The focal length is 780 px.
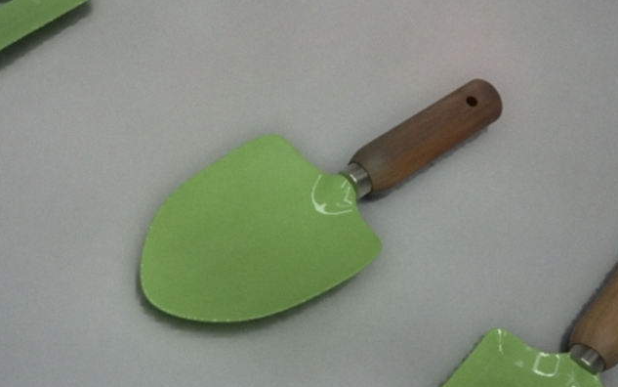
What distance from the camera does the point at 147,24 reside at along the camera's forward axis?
1.146ft

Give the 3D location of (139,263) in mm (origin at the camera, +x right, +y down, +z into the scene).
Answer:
(-64, 26, 298)

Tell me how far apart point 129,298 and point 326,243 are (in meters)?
0.078

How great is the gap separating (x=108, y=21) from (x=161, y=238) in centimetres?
11.0

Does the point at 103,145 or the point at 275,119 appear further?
the point at 275,119

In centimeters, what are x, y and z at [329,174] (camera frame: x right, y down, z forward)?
(0.8, -0.8, 32.5)

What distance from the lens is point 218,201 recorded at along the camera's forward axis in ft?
1.017

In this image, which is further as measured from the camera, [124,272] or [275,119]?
[275,119]

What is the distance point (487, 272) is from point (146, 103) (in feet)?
0.528

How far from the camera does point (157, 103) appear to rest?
1.089ft

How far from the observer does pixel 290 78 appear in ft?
1.165

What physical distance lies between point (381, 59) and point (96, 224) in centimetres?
15.6

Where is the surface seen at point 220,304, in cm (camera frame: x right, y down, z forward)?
(-3.2, 4.0, 28.4)

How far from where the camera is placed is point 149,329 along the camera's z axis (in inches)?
11.31

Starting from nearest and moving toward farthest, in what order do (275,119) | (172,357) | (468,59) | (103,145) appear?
(172,357)
(103,145)
(275,119)
(468,59)

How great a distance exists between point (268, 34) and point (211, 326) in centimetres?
14.3

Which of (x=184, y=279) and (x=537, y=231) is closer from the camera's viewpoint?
(x=184, y=279)

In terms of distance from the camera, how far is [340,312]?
0.309m

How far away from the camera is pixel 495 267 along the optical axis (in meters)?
0.336

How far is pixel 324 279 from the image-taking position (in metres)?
0.294

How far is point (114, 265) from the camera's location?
0.968 feet

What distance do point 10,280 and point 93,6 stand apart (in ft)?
0.430

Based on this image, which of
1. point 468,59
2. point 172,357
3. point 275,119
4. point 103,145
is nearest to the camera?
point 172,357
